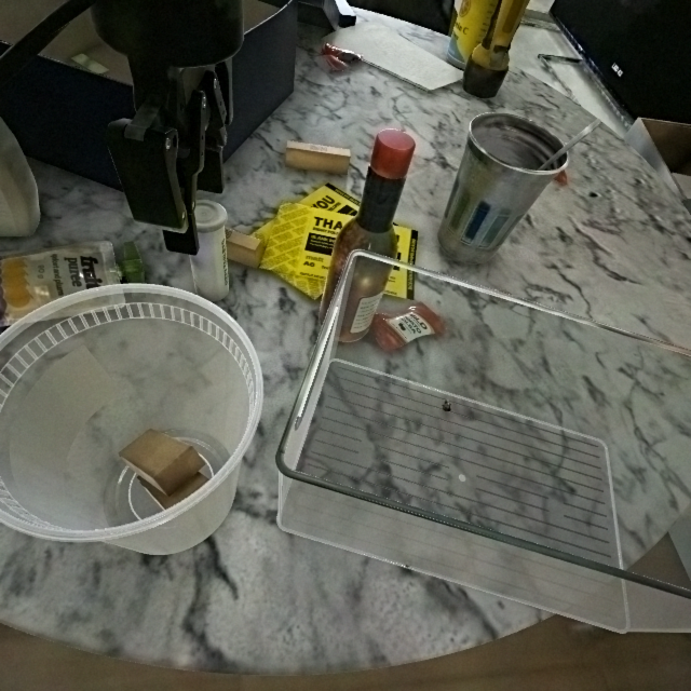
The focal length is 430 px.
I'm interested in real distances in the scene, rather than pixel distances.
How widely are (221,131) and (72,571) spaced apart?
0.30 m

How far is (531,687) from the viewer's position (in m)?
0.89

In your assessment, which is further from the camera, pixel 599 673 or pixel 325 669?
pixel 599 673

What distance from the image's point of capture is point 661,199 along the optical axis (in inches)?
24.62

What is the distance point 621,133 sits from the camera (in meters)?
1.04

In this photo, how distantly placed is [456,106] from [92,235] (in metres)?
0.57

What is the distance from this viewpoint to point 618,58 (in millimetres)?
1053

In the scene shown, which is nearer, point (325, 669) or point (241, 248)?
point (325, 669)

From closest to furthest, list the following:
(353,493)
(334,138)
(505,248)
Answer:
(353,493) < (505,248) < (334,138)

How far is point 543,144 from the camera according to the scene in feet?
1.37

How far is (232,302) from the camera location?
0.39 m

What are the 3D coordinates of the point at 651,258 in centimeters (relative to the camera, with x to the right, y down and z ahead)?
(38.0, -10.8, 53.8)

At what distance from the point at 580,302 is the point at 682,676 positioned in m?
1.03

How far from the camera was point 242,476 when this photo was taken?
1.002 ft

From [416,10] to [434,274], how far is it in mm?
1173

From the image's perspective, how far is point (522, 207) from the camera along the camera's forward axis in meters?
0.41

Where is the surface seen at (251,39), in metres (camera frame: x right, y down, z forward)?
(-0.099, -0.320, 0.453)
